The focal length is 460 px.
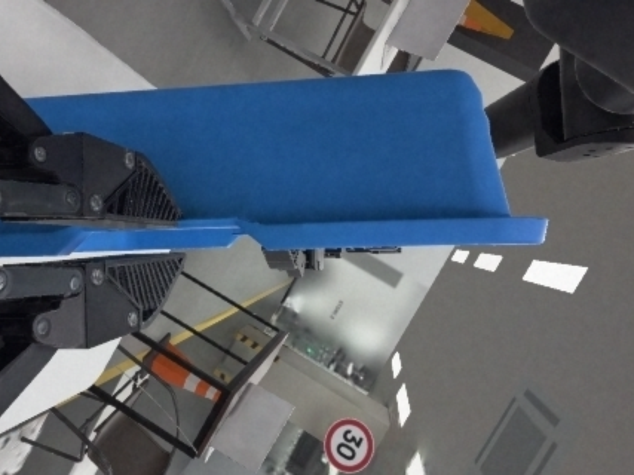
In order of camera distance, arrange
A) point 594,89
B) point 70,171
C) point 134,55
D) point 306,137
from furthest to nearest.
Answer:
point 134,55 > point 594,89 > point 306,137 > point 70,171

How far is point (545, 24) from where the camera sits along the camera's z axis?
14.14 inches

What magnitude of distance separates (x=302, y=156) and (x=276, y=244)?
43 millimetres

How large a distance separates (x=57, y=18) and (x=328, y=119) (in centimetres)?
37.4

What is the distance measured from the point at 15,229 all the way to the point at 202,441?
194.4cm

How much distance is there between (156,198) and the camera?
170 millimetres

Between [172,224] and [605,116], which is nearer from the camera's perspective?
[172,224]

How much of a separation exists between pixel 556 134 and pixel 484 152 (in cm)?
41.2

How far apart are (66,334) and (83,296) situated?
1.2cm

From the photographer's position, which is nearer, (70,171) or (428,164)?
(70,171)

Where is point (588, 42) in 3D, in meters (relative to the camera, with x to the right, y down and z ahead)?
(0.206, -0.148, 0.346)

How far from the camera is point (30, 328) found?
105 mm

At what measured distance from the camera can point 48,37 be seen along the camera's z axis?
1.419 ft

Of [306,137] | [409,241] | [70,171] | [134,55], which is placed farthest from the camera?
[134,55]

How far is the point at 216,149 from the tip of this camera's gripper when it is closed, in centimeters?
4.8

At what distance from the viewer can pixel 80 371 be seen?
888 millimetres

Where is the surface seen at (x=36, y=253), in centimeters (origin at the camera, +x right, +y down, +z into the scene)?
(-11.9, 0.7, 19.3)

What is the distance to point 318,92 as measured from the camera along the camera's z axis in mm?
203

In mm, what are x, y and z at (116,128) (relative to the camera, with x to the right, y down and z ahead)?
(-93, -51, 211)

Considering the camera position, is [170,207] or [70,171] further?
[170,207]

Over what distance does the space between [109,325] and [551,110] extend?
0.552 metres

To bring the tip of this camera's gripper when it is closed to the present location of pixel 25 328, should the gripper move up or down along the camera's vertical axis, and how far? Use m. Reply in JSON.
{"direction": "down", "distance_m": 0.020}

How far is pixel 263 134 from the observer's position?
7.94 inches

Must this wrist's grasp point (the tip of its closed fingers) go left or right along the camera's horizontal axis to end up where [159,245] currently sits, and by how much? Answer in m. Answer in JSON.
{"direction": "left", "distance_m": 0.078}

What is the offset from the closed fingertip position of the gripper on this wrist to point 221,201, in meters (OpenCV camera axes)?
(0.027, -0.017, 0.002)

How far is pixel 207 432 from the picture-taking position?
1913 millimetres

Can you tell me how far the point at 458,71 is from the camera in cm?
20.0
